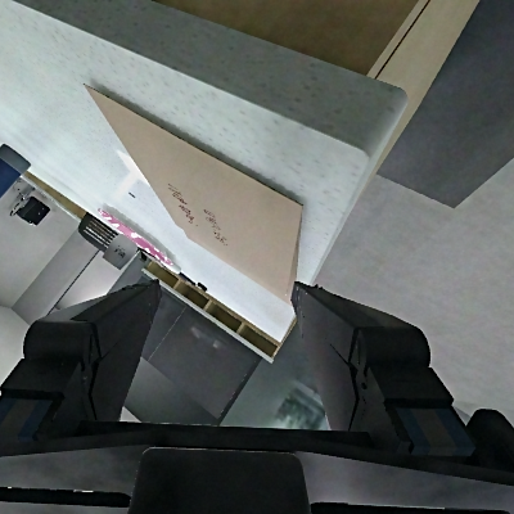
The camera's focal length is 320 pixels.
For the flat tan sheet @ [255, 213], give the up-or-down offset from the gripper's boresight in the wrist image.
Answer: 1.6 centimeters up.
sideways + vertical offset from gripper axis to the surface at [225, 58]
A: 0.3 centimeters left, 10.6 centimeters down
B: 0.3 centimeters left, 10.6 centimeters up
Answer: B: 0.3 centimeters left, 10.6 centimeters up
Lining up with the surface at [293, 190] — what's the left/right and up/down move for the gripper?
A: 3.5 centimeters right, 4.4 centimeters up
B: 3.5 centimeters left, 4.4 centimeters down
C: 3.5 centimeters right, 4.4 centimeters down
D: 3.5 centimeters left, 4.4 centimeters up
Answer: A: 3.5 centimeters right, 4.4 centimeters up
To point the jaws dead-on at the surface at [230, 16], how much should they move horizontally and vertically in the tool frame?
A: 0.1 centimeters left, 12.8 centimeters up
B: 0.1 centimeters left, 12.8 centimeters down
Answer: A: 0.1 centimeters left, 12.8 centimeters up
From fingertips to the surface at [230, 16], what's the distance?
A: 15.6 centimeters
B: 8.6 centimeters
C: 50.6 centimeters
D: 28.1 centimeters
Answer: A: 15.6 centimeters
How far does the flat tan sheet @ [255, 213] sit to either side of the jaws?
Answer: 1.9 centimeters right.
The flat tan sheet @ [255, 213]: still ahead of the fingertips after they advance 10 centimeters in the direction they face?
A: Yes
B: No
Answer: B: No
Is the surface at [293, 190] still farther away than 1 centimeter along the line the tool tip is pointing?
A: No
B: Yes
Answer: B: Yes
